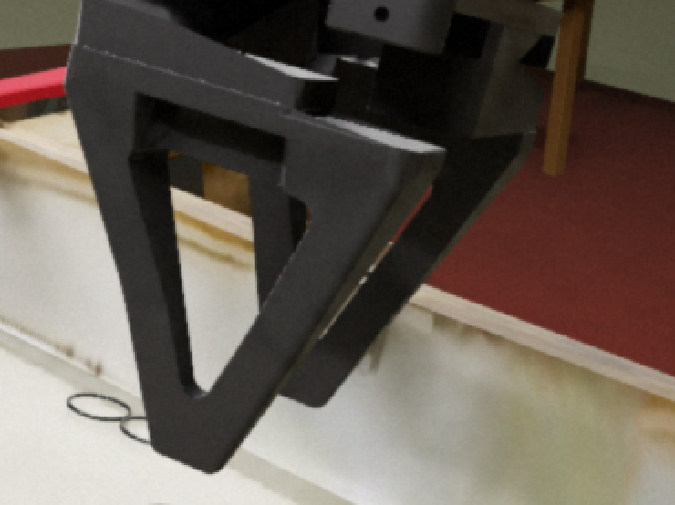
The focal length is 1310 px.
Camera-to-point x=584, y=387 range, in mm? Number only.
315

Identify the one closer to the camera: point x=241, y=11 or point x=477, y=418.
point x=241, y=11

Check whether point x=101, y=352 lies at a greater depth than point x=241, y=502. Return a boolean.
True

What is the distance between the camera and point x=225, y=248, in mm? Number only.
370

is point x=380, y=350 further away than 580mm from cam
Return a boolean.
False

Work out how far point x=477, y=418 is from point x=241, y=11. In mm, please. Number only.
131

